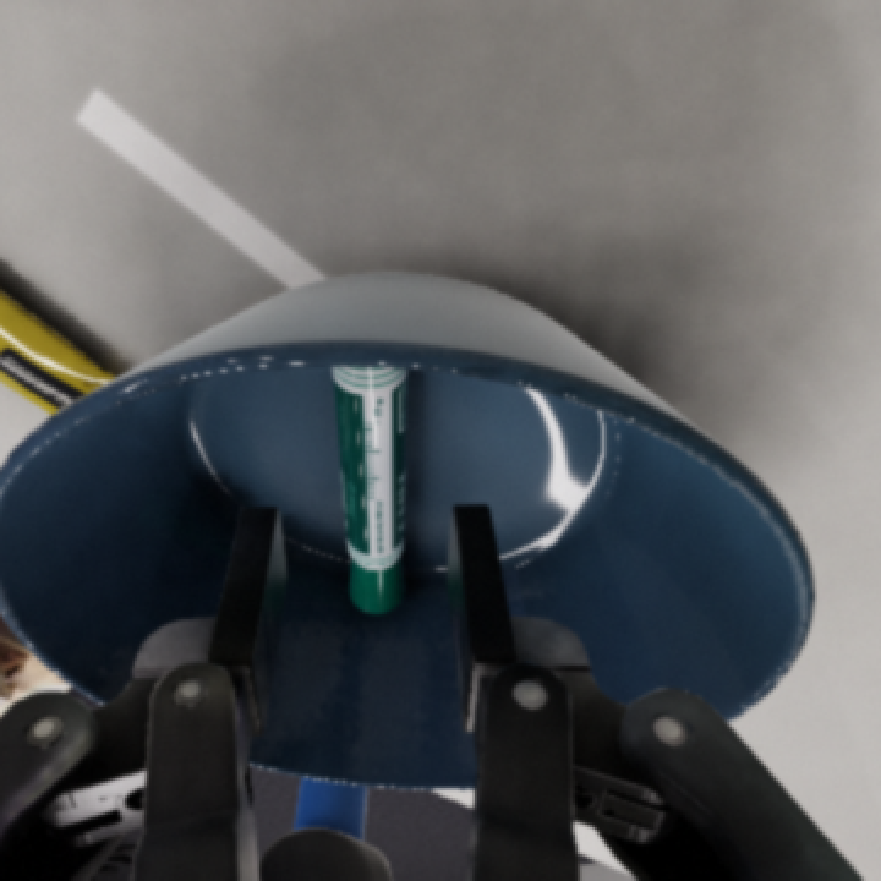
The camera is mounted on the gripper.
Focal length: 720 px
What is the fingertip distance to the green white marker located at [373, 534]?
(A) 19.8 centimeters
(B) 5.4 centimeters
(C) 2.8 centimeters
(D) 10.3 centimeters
(B)
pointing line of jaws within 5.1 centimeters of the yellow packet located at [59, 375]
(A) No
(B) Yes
(A)
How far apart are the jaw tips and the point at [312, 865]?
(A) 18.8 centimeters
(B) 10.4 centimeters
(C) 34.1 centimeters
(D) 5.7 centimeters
(A)
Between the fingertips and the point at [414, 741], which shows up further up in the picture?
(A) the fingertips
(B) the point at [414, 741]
(A)
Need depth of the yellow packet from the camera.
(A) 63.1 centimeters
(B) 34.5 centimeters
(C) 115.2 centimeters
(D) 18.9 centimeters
(D)
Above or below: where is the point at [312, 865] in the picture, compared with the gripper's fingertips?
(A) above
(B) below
(B)
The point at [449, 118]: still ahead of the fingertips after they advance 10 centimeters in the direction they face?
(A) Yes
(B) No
(B)
